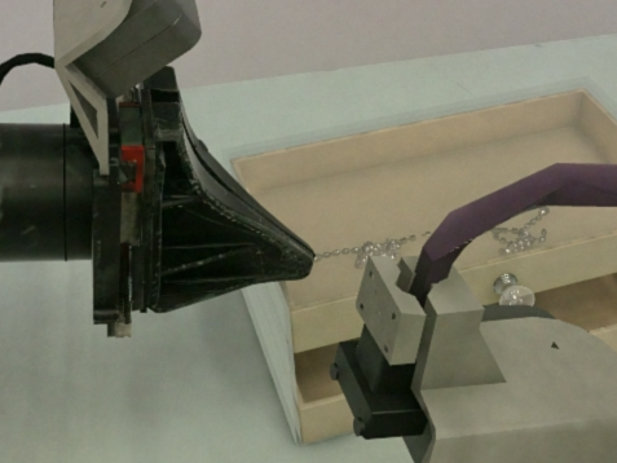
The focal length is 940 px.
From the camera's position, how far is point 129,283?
42.0 cm

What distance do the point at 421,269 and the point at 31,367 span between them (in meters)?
0.42

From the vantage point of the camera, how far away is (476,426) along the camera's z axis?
18.3 centimetres

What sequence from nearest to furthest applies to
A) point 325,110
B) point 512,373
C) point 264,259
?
point 512,373, point 264,259, point 325,110

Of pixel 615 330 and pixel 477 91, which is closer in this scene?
pixel 615 330

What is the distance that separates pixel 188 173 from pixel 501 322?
0.19 m

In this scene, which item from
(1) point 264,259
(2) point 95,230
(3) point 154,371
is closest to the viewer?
(2) point 95,230

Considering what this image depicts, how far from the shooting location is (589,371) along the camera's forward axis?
20.3cm

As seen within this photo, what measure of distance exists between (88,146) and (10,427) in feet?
0.72

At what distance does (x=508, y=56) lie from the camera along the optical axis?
31.96 inches

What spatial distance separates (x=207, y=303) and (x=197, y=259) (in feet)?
0.60

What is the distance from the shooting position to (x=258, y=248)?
16.97 inches

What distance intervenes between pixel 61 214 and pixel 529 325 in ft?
0.71

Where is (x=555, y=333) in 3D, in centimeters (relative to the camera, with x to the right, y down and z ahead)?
(5.6, 2.3, 21.2)

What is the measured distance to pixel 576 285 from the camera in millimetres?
579

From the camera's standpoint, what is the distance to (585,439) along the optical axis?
0.626 feet

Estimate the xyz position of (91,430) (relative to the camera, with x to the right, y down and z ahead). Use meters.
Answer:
(-0.119, 0.109, 0.521)

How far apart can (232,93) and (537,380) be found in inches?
24.20

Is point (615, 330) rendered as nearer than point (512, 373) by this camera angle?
No

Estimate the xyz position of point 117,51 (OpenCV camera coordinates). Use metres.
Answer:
(-0.065, -0.061, 0.320)

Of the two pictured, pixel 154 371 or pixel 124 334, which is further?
pixel 154 371

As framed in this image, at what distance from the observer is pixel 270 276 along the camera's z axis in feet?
1.46

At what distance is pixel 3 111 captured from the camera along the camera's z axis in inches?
30.63
